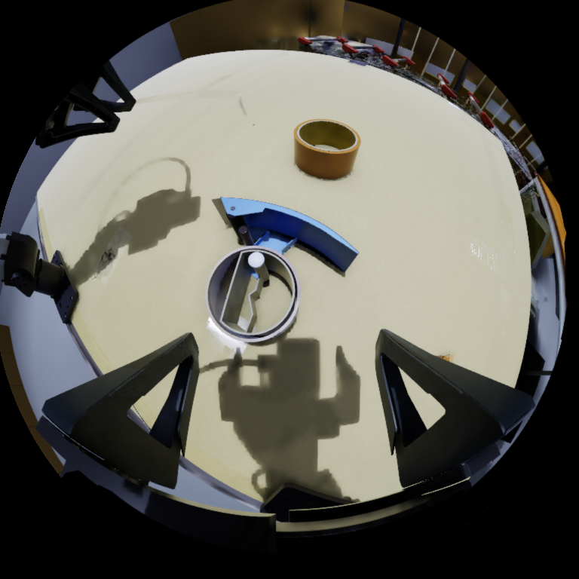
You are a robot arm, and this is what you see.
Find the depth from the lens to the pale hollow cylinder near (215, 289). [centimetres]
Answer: 18.4 centimeters
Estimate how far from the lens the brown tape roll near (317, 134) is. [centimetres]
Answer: 24.7 centimeters
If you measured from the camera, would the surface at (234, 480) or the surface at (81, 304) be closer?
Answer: the surface at (234, 480)
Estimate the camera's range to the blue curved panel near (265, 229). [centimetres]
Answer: 23.1 centimeters
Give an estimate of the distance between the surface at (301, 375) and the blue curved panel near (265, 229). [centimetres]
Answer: 16.6 centimeters
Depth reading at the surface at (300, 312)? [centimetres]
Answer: 20.9 centimeters
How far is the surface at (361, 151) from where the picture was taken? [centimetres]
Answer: 26.5 centimeters
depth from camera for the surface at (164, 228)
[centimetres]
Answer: 24.0 centimeters
